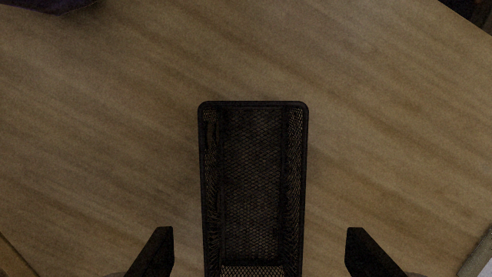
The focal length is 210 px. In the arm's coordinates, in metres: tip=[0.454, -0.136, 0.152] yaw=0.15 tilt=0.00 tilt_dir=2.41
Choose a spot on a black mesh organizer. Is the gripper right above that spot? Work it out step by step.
Black mesh organizer: at (216, 234)
Spot straight below the gripper: (254, 183)
Offset right in the picture: about -0.030 m
Offset up in the picture: about -0.030 m
Picture right, in the arm's axes = (cos(yaw), sin(yaw)) = (cos(0.15), sin(0.15)) = (0.989, 0.149)
Picture up, in the arm's axes = (-sin(yaw), cos(yaw)) = (-0.149, 0.989)
Move = offset right * picture right + offset up * picture up = -0.030 * (0.989, 0.149) + (-0.030) * (-0.149, 0.989) = (-0.025, -0.034) m
Goal = tip + move = (0.454, -0.136) + (-0.025, -0.034) = (0.429, -0.170) m
Distance to move = sqrt((-0.025)^2 + (-0.034)^2) = 0.042 m
Lined up (within 0.02 m)? 0.042 >= 0.02, so no
